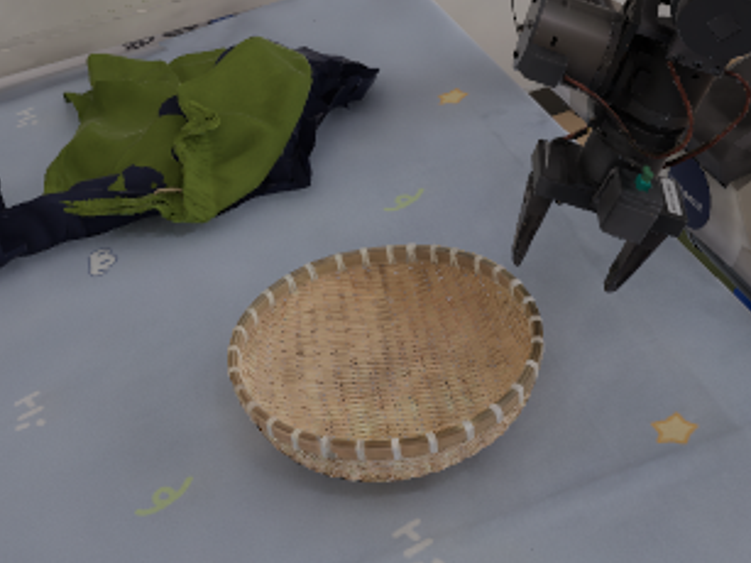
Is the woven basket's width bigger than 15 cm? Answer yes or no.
Yes.

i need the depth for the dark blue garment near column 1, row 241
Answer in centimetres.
131 cm.

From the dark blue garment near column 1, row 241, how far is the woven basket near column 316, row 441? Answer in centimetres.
58 cm.

